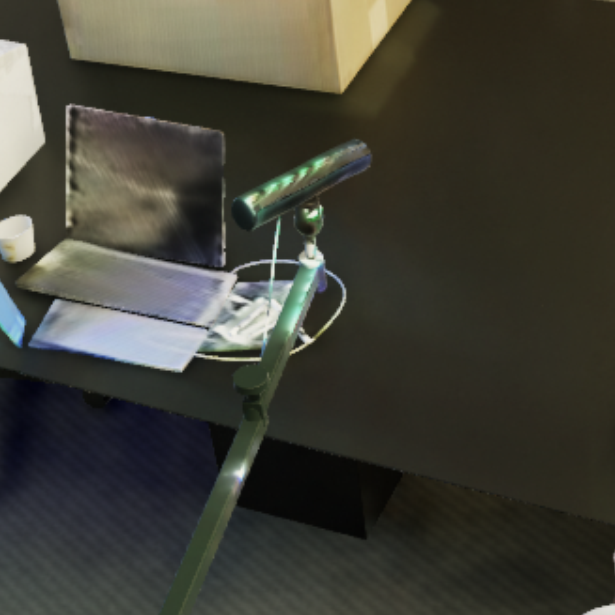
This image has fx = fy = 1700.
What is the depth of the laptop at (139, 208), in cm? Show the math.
Physical span ≈ 29.0 cm
Opposite edges: (120, 308), (157, 120)
Span in pixels = sqrt((157 - 120)^2 + (308 - 120)^2) = 192 px
Depth = focal length * physical span / span in pixels = 1700 * 29.0 / 192 = 256.8 cm
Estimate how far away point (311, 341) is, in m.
2.477
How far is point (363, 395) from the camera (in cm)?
239.0
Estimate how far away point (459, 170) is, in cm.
276.5
